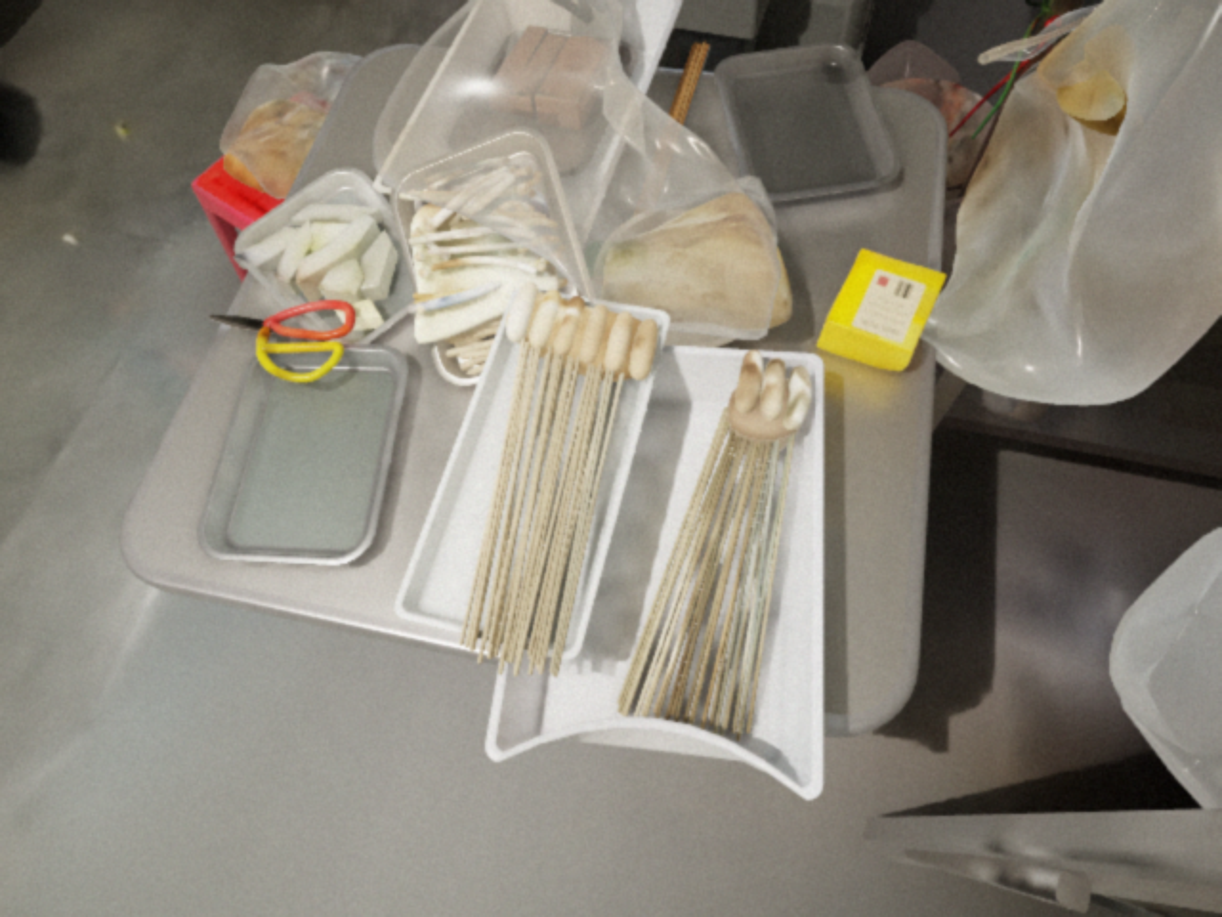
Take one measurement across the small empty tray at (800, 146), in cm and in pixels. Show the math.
Actual size ≈ 18.7 cm
Edge pixels: (731, 141), (878, 101)
Size in the image = √((878 − 731)² + (141 − 101)²) = 152 px
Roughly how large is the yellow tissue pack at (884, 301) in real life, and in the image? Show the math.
Actual size ≈ 11.1 cm
Edge pixels: (858, 361), (901, 262)
Size in the image = √((901 − 858)² + (361 − 262)²) = 108 px
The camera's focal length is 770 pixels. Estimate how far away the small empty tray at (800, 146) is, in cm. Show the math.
Distance = focal length × actual size / size in the image = 770 × 18.7 / 152 = 94.7 cm
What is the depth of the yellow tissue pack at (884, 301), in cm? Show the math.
Distance = focal length × actual size / size in the image = 770 × 11.1 / 108 = 79.1 cm
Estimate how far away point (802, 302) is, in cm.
84.6
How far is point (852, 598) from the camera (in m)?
0.704
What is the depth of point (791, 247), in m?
0.879
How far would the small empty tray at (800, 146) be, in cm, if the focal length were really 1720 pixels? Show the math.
Distance = focal length × actual size / size in the image = 1720 × 18.7 / 152 = 211.6 cm
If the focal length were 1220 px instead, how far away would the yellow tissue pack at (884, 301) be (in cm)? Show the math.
Distance = focal length × actual size / size in the image = 1220 × 11.1 / 108 = 125.4 cm
